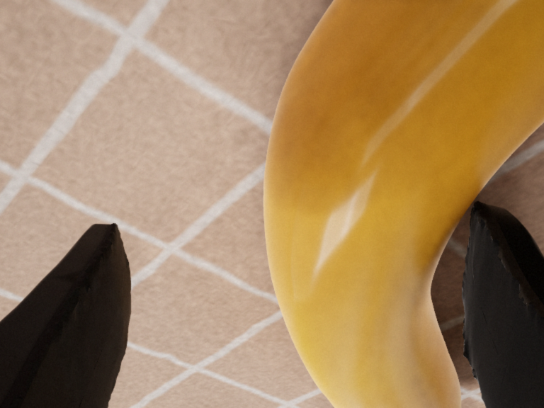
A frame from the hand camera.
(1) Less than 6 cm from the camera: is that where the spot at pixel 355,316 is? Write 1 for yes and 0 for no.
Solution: 0
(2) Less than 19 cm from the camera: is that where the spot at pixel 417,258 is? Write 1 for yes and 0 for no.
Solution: 1
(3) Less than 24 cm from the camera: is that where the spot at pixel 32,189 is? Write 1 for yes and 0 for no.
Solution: 1
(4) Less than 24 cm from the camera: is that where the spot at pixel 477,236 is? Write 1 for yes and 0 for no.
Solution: 1
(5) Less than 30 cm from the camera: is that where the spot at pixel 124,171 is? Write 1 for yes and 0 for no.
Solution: 1
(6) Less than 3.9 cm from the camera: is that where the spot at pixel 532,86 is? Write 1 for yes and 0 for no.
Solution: 0
